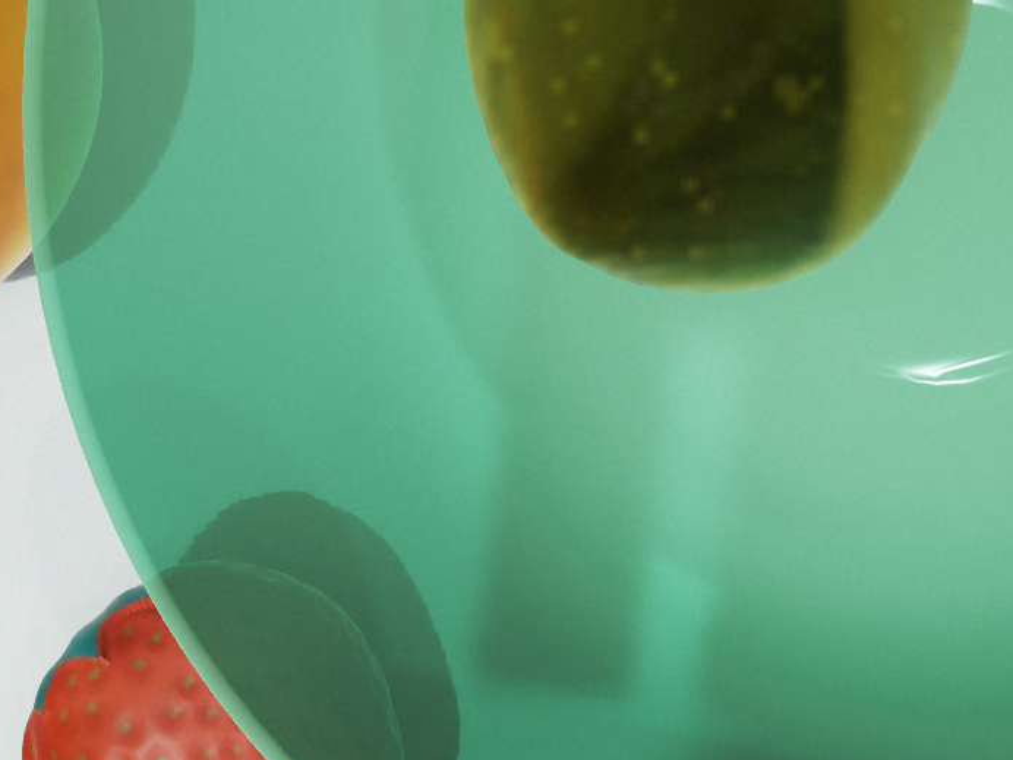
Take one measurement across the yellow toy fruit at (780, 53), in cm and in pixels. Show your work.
Real size ~ 5.2 cm
Edges: (466, 53), (963, 53)
Size in the image = 963 - 466 = 497 px
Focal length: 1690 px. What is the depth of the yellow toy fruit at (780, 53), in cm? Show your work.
Depth = focal length * real size / size in the image = 1690 * 5.2 / 497 = 17.7 cm
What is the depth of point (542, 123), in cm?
17.0
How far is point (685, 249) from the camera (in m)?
0.18
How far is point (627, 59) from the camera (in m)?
0.16
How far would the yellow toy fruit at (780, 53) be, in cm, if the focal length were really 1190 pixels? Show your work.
Depth = focal length * real size / size in the image = 1190 * 5.2 / 497 = 12.5 cm
